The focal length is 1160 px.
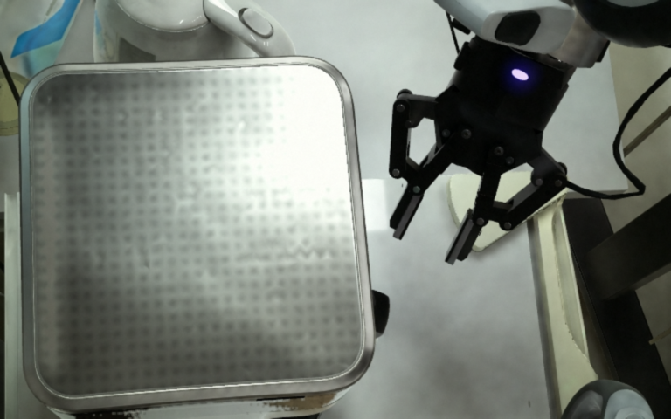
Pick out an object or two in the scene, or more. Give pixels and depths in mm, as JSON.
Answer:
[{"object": "coffee machine", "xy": [171, 308], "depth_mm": 652}]

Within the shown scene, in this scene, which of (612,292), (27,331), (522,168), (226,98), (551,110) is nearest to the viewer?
(27,331)

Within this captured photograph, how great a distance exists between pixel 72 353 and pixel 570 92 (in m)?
0.765

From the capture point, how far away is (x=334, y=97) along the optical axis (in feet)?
2.286

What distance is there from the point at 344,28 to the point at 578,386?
1.509 ft

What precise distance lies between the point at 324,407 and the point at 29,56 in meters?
0.616

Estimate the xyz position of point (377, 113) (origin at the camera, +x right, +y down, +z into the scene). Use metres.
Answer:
(0.044, -0.101, 1.227)

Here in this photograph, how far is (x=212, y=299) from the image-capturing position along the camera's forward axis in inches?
25.81

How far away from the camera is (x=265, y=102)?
69.1 cm

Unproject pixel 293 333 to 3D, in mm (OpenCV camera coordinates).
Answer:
(-23, 70, 656)

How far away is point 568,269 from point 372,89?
0.958 feet

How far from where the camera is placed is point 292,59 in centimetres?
70.2

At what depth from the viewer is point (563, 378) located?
1.040m

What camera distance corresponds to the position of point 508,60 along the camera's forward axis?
29.96 inches

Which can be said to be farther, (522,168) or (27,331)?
(522,168)

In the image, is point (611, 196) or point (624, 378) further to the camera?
point (624, 378)

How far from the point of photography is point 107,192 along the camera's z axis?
665 millimetres

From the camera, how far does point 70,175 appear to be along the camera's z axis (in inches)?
26.20
